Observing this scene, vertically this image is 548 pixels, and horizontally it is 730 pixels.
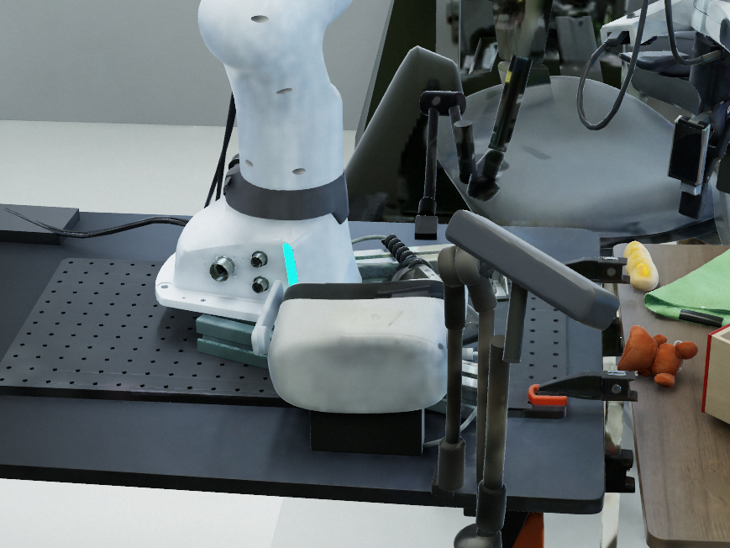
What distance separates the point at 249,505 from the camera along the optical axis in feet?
9.37

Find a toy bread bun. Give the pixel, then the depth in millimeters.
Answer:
(643, 271), 1961 millimeters

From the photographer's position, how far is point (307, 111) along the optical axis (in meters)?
1.69

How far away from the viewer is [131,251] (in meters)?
2.05

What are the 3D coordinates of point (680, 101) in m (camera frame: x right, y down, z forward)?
(0.560, -0.306, 2.968)

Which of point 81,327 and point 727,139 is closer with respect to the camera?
point 727,139

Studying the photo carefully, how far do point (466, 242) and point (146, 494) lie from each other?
1.66 meters

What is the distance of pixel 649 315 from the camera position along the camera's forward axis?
1908 mm

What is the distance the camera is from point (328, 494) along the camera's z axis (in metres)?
1.60

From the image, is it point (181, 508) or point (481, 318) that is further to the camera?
point (181, 508)

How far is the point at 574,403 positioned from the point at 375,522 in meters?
1.13

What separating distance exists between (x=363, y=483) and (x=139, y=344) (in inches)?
13.96

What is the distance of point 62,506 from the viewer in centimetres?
287.1

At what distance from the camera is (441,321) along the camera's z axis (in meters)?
1.58

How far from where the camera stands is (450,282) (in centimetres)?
145.1

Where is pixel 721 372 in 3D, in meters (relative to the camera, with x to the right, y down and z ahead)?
(0.354, 0.098, 1.662)

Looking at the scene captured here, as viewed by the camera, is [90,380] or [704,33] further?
[90,380]

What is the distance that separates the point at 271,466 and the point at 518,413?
0.853 ft

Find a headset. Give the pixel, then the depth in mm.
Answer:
(381, 322), 1560 mm

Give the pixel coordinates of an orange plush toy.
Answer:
[653,361]
